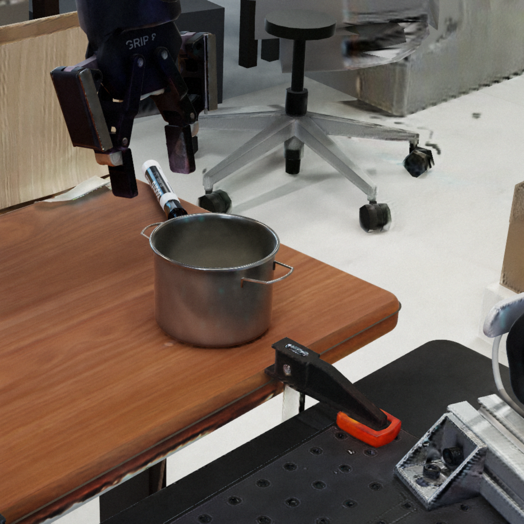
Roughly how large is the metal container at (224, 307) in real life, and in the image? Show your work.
Actual size ≈ 10.4 cm
Edge pixels: (154, 289), (291, 266)
Apparent size = √((291 − 154)² + (289 − 266)²) = 139 px
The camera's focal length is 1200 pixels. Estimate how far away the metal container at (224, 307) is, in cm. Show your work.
Distance = focal length × actual size ÷ apparent size = 1200 × 10.4 ÷ 139 = 89.8 cm
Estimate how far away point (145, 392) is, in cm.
83.2
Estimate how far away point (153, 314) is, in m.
0.930
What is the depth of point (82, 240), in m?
1.039
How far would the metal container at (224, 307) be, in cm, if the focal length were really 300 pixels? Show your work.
Distance = focal length × actual size ÷ apparent size = 300 × 10.4 ÷ 139 = 22.4 cm
